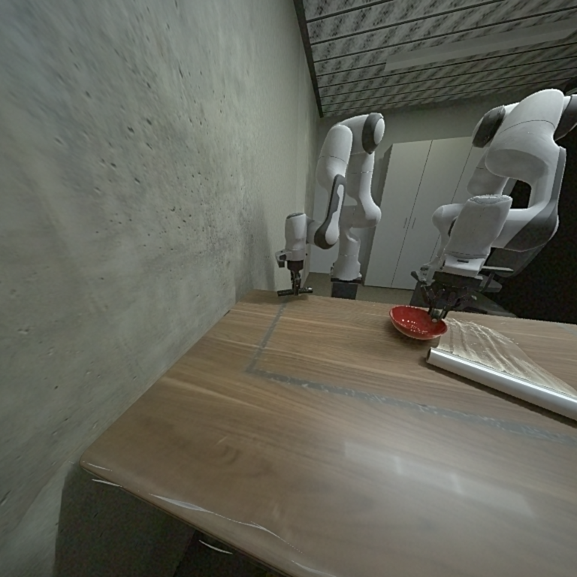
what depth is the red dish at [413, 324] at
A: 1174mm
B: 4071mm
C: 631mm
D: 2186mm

C

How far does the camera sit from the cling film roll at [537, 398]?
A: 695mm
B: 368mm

B

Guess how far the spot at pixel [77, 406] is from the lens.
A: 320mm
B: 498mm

A

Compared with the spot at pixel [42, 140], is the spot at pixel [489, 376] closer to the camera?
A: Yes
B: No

B

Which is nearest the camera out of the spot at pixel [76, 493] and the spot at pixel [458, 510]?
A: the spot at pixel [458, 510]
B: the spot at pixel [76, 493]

A

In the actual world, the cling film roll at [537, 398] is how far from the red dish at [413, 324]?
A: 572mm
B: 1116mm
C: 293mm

C

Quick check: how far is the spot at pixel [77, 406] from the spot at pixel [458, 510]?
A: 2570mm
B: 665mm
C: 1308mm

B

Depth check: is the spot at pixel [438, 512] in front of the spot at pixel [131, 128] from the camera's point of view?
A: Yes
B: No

A

